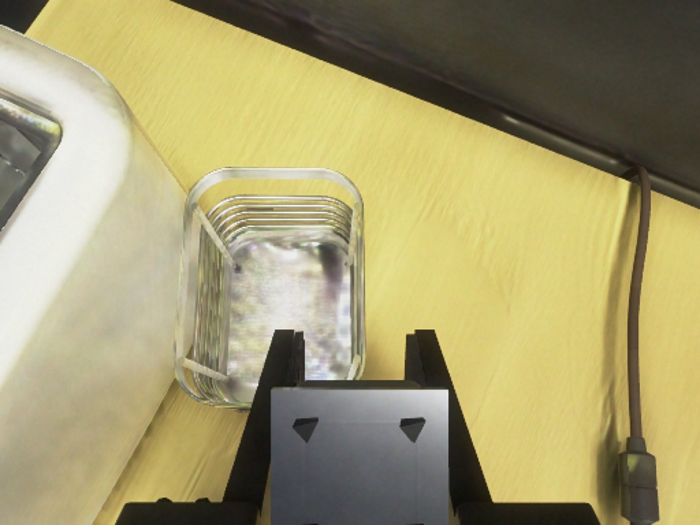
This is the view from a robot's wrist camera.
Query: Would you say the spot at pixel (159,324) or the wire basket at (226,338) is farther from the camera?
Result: wire basket at (226,338)
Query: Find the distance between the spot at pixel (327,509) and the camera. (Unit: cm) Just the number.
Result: 8.7
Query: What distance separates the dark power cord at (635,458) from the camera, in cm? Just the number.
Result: 28.8
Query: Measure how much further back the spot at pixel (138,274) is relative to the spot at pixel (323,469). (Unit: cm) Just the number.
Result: 13.7
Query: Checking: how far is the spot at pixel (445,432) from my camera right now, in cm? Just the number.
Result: 8.7
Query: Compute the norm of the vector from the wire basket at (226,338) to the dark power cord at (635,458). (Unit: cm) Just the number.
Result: 22.3
